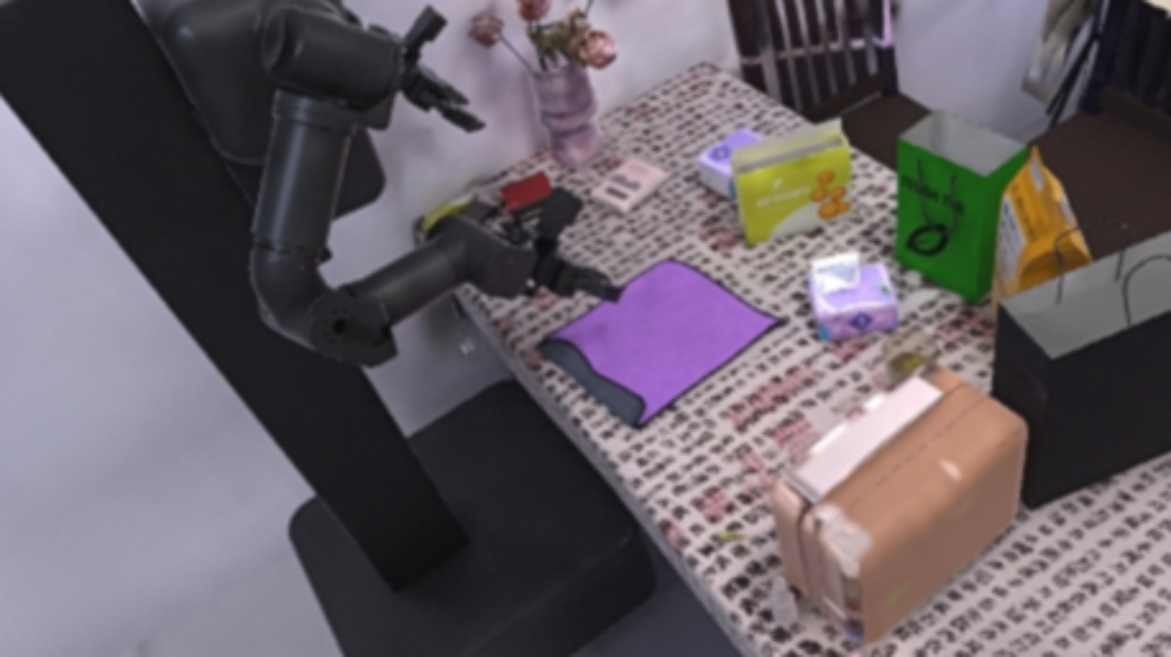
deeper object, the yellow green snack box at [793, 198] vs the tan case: yellow green snack box
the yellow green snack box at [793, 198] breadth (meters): 0.20
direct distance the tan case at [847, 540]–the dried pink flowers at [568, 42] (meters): 1.12
